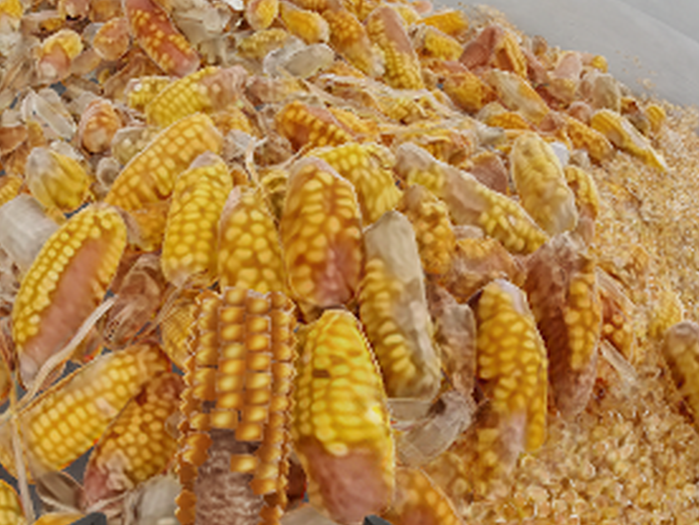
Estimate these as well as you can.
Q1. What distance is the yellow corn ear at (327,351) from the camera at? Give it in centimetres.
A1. ~16.8 centimetres

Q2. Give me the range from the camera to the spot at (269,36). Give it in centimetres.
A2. ~38.2 centimetres

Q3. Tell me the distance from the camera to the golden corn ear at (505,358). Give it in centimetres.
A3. ~20.3 centimetres

